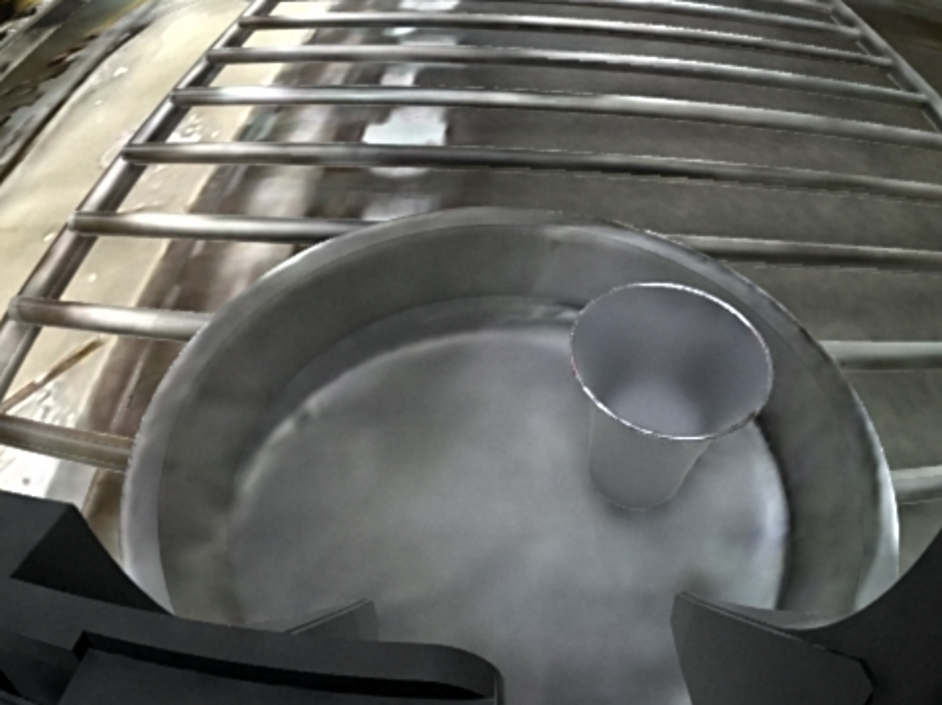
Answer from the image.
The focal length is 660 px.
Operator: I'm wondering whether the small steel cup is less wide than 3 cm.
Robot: No.
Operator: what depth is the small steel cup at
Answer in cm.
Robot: 22.1 cm.
